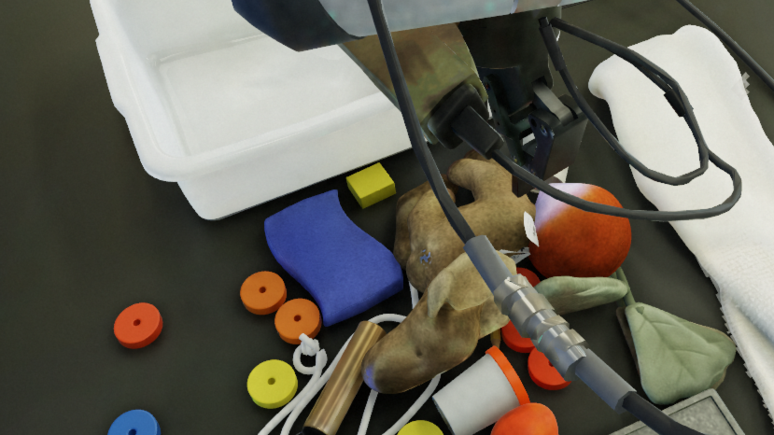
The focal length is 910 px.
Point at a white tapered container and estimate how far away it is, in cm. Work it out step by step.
Position in the image: (476, 411)
Edge pixels: (458, 375), (491, 423)
Size in the image = sqrt((491 - 458)**2 + (423 - 375)**2) = 58 px
Physical size ~ 3.9 cm
Distance from the camera = focal length * physical size / size in the image = 910 * 3.9 / 58 = 61.2 cm
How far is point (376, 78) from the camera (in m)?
0.453
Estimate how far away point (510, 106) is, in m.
0.556
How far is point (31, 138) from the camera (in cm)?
84.2
